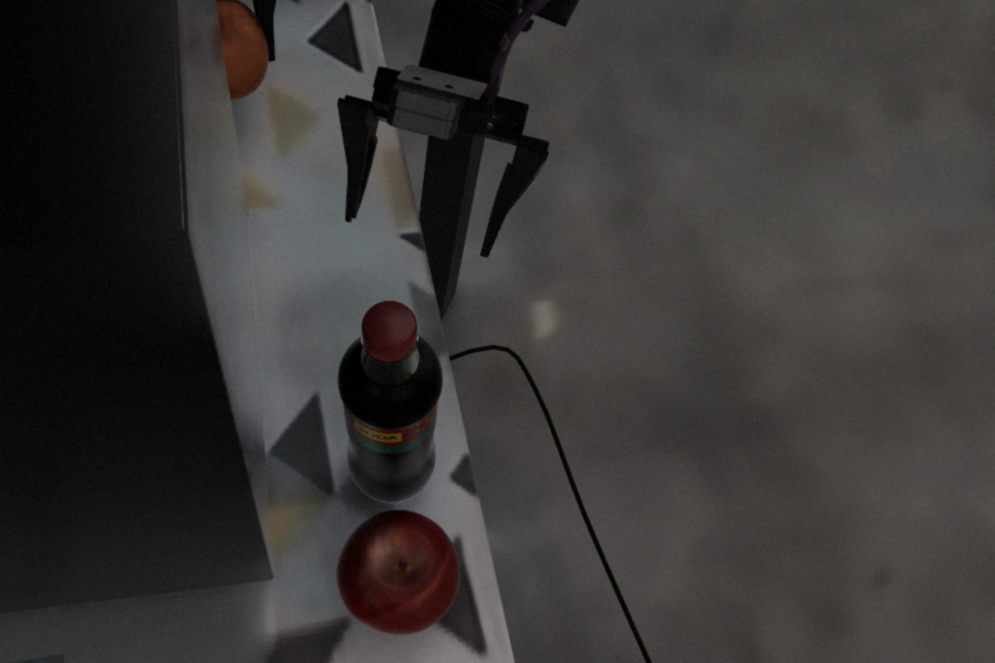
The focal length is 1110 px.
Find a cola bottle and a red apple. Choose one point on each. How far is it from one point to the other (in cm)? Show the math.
Cola bottle: pixel (401, 454), depth ≈ 72.0 cm
Red apple: pixel (411, 590), depth ≈ 72.6 cm
Gap in the image plane ≈ 9.0 cm
Depth gap = 72.6 - 72.0 = 0.6 cm
Distance = √(gap in the image plane² + depth gap²) = √(9.0² + 0.6²) = 9.0 cm
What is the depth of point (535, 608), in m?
1.563
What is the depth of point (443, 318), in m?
1.757
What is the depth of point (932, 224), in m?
1.901
